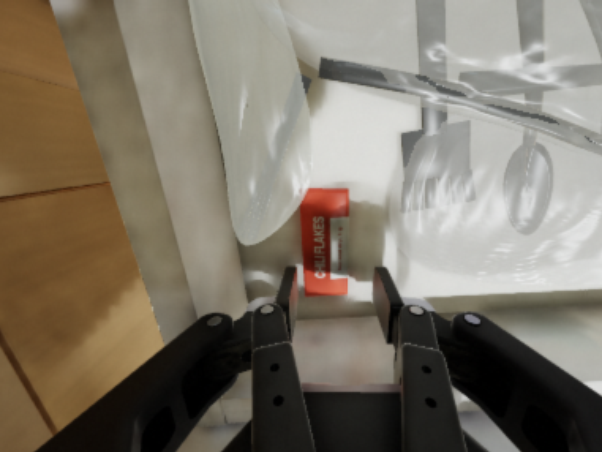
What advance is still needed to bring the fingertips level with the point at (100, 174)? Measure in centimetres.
Approximately 9.0 centimetres.

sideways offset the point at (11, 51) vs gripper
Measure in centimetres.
Looks like 17.3 centimetres to the left.

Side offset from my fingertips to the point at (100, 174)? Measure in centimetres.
That's 20.5 centimetres to the left.

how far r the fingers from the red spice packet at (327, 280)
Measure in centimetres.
0.8 centimetres.

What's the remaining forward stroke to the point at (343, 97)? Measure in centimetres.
Estimated 0.8 centimetres.

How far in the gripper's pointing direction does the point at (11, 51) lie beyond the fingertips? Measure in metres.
It's 0.024 metres.

